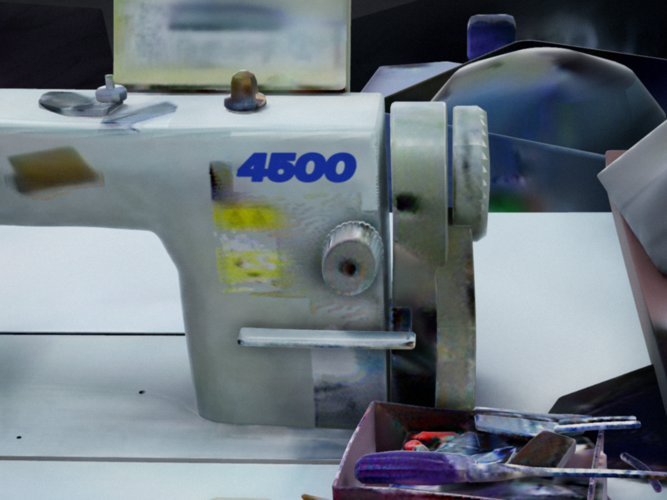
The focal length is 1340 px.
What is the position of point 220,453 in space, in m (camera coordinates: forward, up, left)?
(0.897, -0.136, 0.075)

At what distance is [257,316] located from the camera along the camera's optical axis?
2.934 feet

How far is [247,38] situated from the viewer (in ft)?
2.986

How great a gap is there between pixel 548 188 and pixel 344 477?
0.623 meters

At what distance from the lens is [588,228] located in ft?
3.988

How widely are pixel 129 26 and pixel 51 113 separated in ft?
0.279

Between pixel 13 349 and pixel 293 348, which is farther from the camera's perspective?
pixel 13 349

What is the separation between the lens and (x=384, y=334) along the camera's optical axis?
0.868 m

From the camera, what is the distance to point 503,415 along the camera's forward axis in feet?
2.752

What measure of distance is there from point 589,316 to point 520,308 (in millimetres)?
55

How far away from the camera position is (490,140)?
137.1 centimetres

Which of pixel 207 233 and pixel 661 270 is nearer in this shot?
pixel 207 233

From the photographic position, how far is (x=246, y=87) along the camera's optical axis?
0.874 m

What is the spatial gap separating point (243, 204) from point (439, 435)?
193 mm

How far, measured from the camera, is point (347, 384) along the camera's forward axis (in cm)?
90.3

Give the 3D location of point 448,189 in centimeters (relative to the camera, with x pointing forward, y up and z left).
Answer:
(142.8, 6.4, -12.3)

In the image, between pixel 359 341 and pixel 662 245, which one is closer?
pixel 359 341

